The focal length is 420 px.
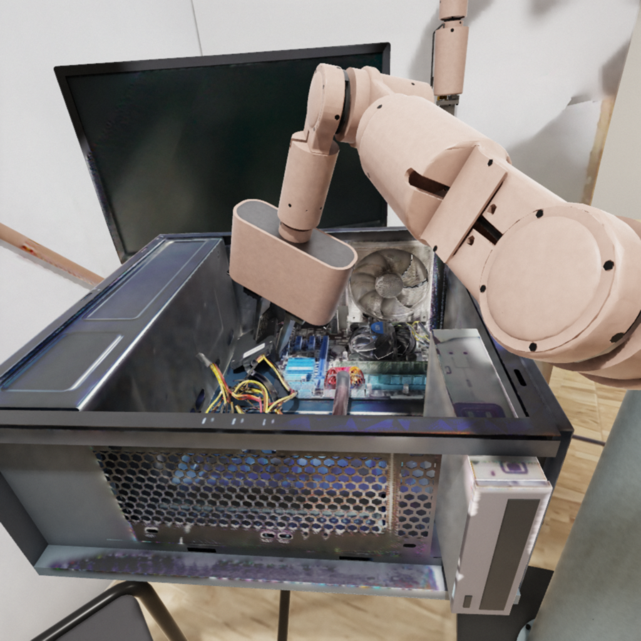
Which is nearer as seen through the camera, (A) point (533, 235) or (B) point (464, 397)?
(A) point (533, 235)

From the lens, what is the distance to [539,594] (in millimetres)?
1016

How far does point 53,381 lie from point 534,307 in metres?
0.347

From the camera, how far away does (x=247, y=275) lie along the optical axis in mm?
511

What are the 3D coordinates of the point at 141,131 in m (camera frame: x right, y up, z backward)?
(-0.314, 0.331, -0.736)

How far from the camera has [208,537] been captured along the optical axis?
37.1 cm

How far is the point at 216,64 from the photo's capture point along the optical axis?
70.6cm

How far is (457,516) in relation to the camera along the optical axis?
0.291 meters

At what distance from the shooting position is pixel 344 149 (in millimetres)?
825

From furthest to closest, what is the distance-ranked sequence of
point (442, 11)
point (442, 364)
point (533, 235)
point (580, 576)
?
point (442, 11), point (580, 576), point (442, 364), point (533, 235)

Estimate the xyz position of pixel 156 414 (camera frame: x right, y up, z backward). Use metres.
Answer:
(-0.111, -0.064, -0.284)

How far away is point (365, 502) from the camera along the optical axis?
0.404 m

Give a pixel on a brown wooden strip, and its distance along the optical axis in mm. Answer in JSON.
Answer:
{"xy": [20, 240], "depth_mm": 751}

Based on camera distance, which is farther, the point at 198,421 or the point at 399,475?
the point at 399,475

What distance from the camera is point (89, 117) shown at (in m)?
0.709

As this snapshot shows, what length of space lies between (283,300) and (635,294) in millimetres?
392

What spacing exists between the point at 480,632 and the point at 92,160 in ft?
4.172

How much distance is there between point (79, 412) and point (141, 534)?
157 millimetres

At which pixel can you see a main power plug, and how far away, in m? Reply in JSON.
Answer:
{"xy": [331, 384], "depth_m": 0.525}
